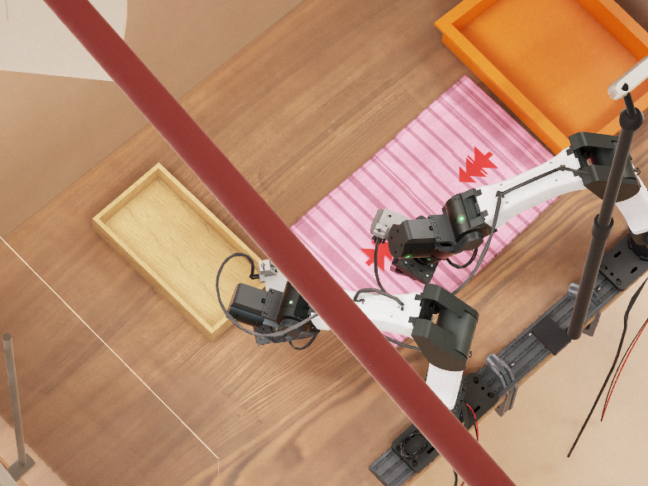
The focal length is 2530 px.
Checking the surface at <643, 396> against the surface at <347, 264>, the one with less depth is the surface at <347, 264>.
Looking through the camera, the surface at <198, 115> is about 15 ft away.
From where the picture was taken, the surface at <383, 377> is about 8 ft away.
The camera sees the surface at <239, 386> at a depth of 14 ft.
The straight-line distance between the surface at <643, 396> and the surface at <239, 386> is 4 ft.
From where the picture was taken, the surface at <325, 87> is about 15 ft away.
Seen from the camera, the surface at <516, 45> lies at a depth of 15 ft.
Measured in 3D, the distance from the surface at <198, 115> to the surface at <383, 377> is 7 ft.
